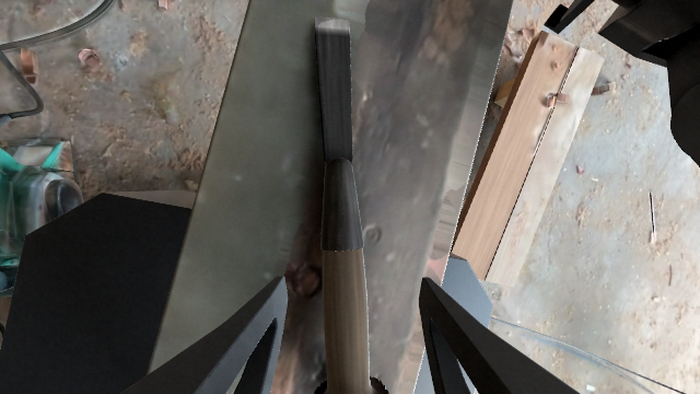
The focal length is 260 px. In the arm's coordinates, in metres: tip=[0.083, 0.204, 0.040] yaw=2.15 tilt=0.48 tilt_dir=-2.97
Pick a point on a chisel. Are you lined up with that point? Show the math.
Chisel: pixel (346, 290)
Going straight down, the gripper lands at: (338, 260)
Error right in the image ≈ 0.005 m
Error up in the image ≈ -0.016 m
Image right, in the arm's axes = (cos(yaw), sin(yaw)) = (cos(2.15), sin(2.15)) = (-0.547, 0.837)
Image up, in the arm's axes = (-sin(yaw), cos(yaw)) = (-0.837, -0.547)
Move = error right × image right + error up × image up = 0.005 × (-0.547, 0.837) + (-0.016) × (-0.837, -0.547) = (0.011, 0.013) m
Target = tip + move = (0.083, 0.204) + (0.011, 0.013) = (0.094, 0.217) m
Distance to move = √(0.011² + 0.013²) = 0.017 m
Lined up (within 0.02 m)? 0.017 < 0.02, so yes
